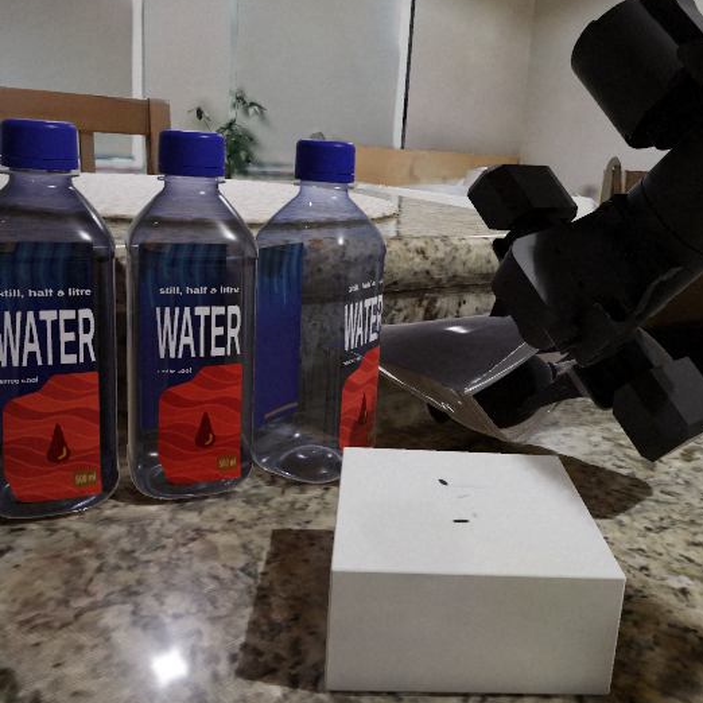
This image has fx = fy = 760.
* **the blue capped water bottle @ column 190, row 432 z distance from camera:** 36.8 cm
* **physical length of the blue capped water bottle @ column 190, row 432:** 15.6 cm
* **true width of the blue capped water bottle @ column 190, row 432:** 6.0 cm
